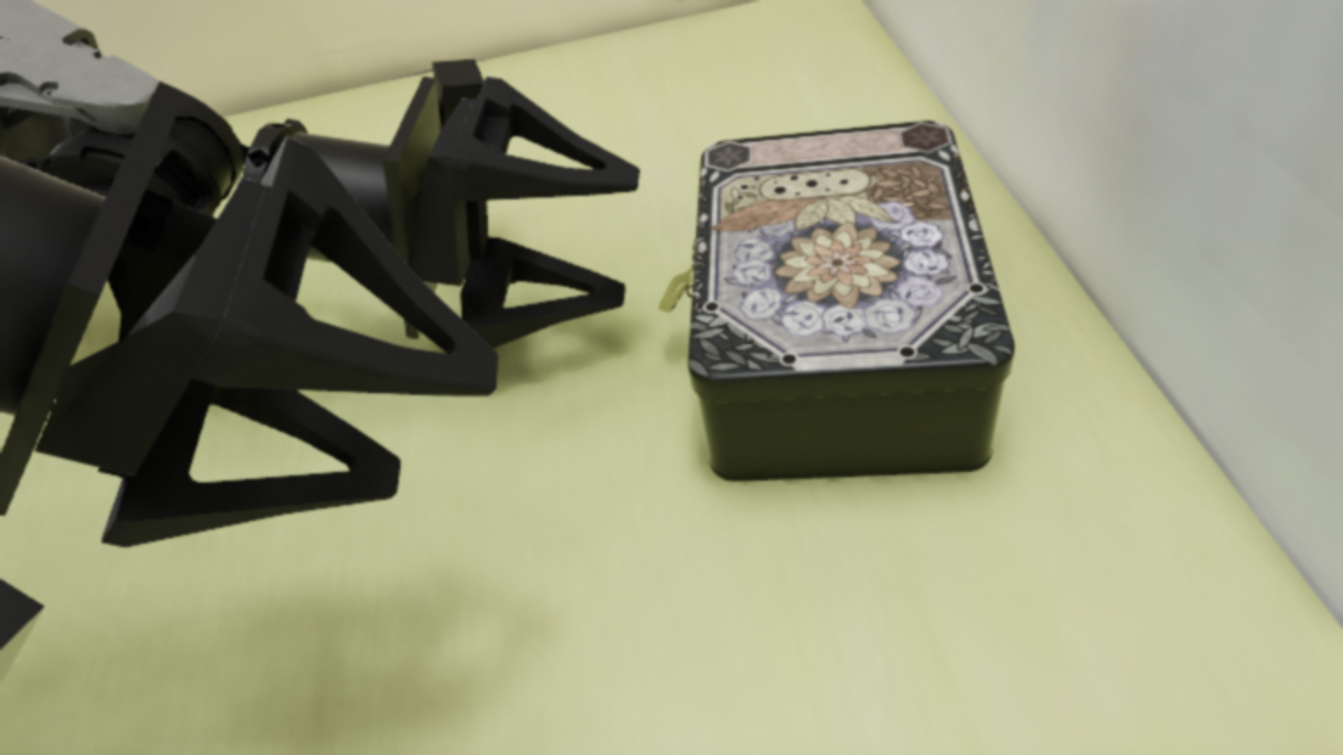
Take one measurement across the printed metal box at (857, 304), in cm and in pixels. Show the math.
Real size ~ 12.6 cm
Opposite edges: (690, 321), (1000, 290)
Size in pixels = sqrt((1000 - 690)**2 + (321 - 290)**2) = 312 px
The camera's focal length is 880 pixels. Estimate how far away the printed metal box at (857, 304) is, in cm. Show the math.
Distance from the camera = focal length * real size / size in pixels = 880 * 12.6 / 312 = 35.5 cm
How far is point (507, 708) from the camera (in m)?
0.339
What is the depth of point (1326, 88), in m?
0.297
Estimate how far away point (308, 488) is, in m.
0.265
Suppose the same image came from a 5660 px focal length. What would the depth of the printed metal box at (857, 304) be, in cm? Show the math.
Distance from the camera = focal length * real size / size in pixels = 5660 * 12.6 / 312 = 228.6 cm
